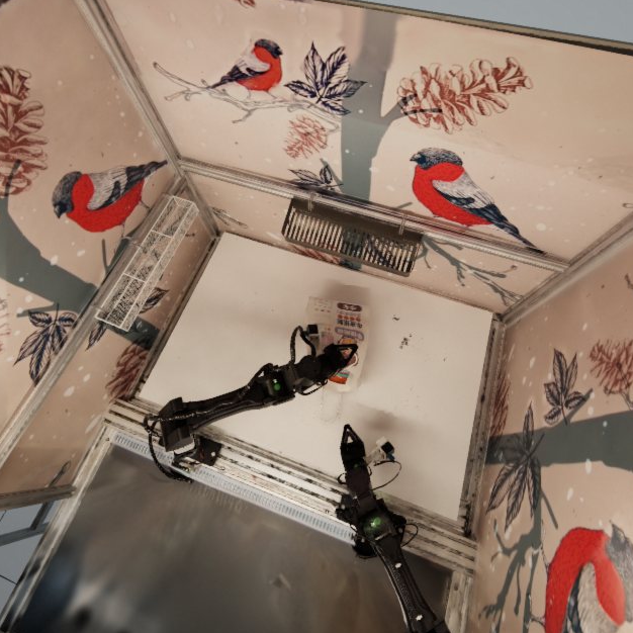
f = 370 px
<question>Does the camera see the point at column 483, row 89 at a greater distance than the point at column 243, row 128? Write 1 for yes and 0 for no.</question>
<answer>0</answer>
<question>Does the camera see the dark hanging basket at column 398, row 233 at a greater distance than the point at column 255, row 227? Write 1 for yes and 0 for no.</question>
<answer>0</answer>
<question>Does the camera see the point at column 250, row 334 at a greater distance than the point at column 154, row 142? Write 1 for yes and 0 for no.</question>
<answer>1</answer>
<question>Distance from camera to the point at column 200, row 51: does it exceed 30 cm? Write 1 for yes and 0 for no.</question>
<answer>1</answer>
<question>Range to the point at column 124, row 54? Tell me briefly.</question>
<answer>I'd say 81.3 cm.</answer>
